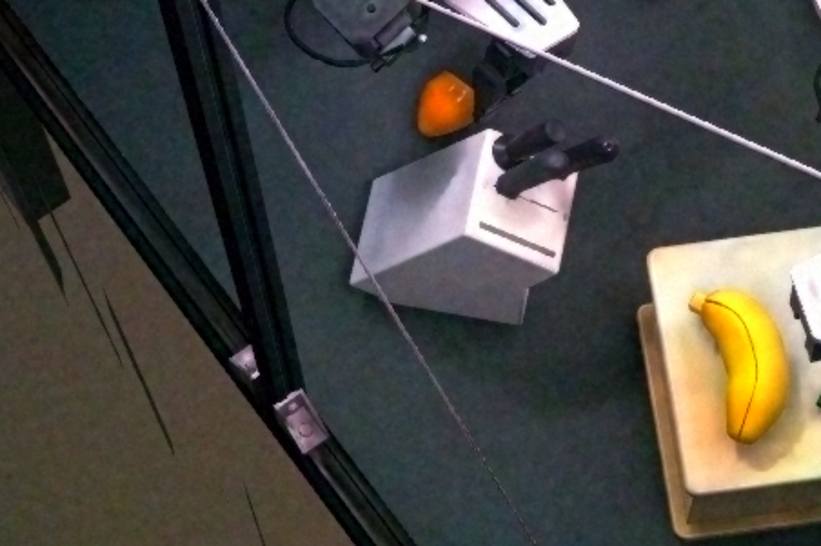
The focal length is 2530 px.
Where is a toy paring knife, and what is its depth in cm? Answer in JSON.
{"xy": [594, 156], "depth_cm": 146.0}
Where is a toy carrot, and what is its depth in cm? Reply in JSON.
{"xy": [444, 93], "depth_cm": 160.2}
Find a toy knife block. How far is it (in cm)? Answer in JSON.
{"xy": [469, 234], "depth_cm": 145.6}
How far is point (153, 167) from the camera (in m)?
1.624
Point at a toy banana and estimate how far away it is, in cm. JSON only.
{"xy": [745, 332], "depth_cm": 141.9}
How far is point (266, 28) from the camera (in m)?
1.663
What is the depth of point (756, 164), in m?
1.619
